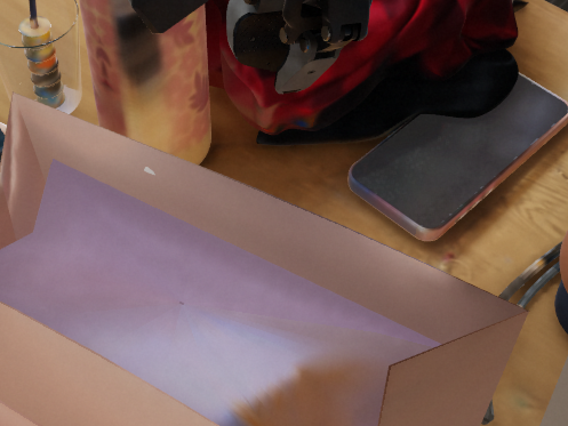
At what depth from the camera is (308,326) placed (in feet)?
1.462

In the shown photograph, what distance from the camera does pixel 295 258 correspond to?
18.82 inches

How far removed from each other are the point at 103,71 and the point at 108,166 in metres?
0.236

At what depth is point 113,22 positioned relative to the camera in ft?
2.228

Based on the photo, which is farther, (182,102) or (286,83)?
(182,102)

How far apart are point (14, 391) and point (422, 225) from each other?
0.354 metres

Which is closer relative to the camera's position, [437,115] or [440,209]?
[440,209]

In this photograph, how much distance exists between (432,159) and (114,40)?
24.0 cm

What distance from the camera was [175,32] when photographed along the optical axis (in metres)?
0.692

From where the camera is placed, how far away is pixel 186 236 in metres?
0.475

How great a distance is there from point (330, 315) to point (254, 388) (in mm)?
45

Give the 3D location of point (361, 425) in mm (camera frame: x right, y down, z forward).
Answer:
(30, 82, 442)

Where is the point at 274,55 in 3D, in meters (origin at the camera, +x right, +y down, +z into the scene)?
(-0.005, -0.089, 0.644)

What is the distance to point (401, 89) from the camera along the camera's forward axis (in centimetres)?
81.4

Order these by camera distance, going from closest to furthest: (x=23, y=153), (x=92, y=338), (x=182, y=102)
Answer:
1. (x=92, y=338)
2. (x=23, y=153)
3. (x=182, y=102)

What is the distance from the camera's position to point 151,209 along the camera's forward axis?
0.490m

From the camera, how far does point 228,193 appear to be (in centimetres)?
46.3
